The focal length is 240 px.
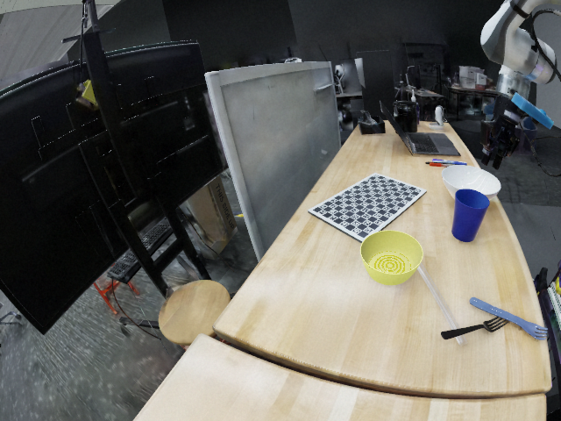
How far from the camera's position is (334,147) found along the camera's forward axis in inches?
61.22

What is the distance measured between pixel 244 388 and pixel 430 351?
0.922 feet

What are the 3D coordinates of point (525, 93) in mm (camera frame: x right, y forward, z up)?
(543, 288, 259)

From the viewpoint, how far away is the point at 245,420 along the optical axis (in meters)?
0.240

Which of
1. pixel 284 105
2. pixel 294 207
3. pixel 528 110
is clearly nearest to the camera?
pixel 528 110

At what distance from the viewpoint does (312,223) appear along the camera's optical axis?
609mm

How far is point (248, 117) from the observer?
678 millimetres

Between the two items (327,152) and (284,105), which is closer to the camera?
(284,105)

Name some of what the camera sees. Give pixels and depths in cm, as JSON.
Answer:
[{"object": "clear plastic tube", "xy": [450, 320], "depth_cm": 28.9}, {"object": "checkered board", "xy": [368, 199], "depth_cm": 63.6}, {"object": "blue cup", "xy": [472, 203], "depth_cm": 42.8}, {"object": "canister", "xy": [408, 120], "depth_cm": 103.5}, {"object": "yellow bowl", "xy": [404, 252], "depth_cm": 43.8}, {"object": "laptop", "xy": [417, 146], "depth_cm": 89.0}]

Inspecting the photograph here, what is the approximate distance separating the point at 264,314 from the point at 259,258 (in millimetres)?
417

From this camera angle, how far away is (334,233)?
555 mm

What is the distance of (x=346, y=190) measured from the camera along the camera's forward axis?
700 millimetres

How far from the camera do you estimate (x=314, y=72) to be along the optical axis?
3.700 ft

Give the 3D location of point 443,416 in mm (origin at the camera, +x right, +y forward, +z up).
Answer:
(211, 178, -265)

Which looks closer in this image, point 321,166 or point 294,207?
point 294,207

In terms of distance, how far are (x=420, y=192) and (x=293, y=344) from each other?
536 mm

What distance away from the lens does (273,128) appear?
0.819 m

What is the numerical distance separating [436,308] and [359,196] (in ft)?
1.299
